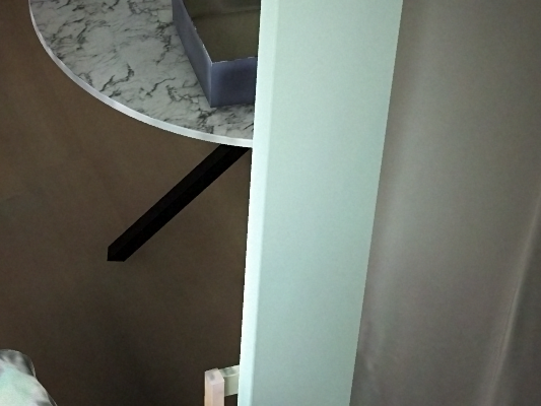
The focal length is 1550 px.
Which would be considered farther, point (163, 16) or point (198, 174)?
point (198, 174)

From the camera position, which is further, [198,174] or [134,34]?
[198,174]

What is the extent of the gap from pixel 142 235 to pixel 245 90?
793mm

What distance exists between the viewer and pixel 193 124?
2949 millimetres

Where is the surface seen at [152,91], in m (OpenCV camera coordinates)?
(-0.230, -0.217, 3.016)

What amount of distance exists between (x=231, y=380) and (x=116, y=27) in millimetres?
816

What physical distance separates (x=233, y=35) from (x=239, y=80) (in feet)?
0.78

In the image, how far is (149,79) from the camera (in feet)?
9.99

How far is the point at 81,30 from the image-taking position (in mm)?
3153

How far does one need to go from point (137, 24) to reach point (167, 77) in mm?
187

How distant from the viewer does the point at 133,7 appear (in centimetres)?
322.3

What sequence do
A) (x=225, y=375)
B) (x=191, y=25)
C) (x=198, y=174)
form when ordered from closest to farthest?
(x=225, y=375), (x=191, y=25), (x=198, y=174)

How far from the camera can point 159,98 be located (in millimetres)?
3001

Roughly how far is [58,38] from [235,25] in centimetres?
36.4

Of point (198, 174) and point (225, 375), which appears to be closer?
point (225, 375)

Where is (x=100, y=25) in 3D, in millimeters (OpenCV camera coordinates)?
(-347, -363, 3169)

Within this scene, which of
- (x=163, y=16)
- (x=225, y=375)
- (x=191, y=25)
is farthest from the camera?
(x=163, y=16)

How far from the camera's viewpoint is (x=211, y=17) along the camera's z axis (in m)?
3.21

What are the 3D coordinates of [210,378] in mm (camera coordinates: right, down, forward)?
(-107, 313, 2766)

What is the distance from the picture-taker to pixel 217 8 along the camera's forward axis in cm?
320.6

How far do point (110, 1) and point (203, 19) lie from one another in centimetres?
20.4

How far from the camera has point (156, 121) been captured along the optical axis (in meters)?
2.96

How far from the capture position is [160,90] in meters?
3.02
